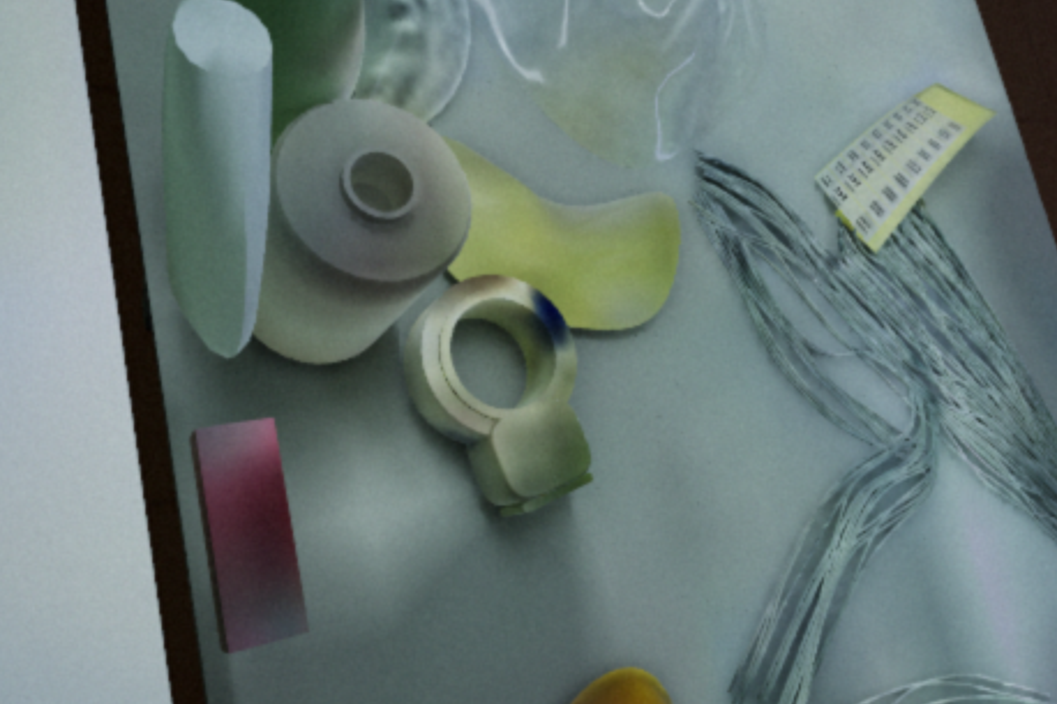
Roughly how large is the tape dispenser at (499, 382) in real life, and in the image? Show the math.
Physical size ≈ 14.0 cm
Edge pixels: (451, 286), (557, 498)
Apparent size = √((557 - 451)² + (498 - 286)²) = 237 px
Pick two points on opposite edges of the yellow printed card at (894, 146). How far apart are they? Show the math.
Physical size ≈ 7.1 cm
Edge pixels: (872, 127), (932, 179)
Apparent size = √((932 - 872)² + (179 - 127)²) = 79 px
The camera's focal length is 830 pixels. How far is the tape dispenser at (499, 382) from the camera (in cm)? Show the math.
Depth = focal length · physical size / apparent size = 830 · 14.0 / 237 = 49.0 cm
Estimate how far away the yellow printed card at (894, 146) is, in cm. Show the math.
Depth = focal length · physical size / apparent size = 830 · 7.1 / 79 = 74.6 cm
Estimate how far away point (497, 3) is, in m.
0.59
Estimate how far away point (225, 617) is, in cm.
29.6
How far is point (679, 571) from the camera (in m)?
0.56
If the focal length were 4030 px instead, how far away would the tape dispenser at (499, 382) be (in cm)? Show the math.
Depth = focal length · physical size / apparent size = 4030 · 14.0 / 237 = 238.1 cm
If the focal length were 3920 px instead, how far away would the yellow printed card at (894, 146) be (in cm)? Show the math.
Depth = focal length · physical size / apparent size = 3920 · 7.1 / 79 = 352.3 cm
